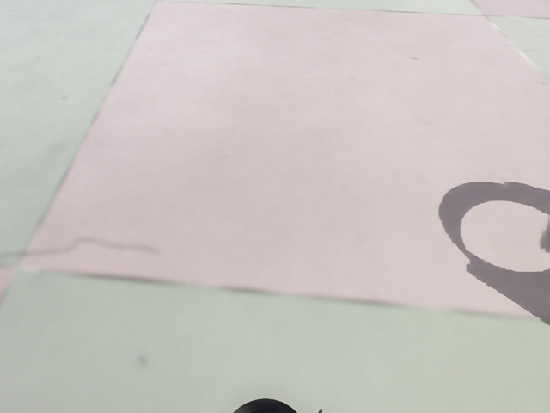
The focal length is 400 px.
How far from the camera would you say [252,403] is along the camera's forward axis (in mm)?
81

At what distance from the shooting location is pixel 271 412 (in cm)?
8.1

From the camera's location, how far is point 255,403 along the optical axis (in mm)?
81

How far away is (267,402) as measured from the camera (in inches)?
3.18

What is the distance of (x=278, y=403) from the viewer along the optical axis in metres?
0.081

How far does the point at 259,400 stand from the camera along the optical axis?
0.266 feet

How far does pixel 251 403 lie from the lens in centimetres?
8.1
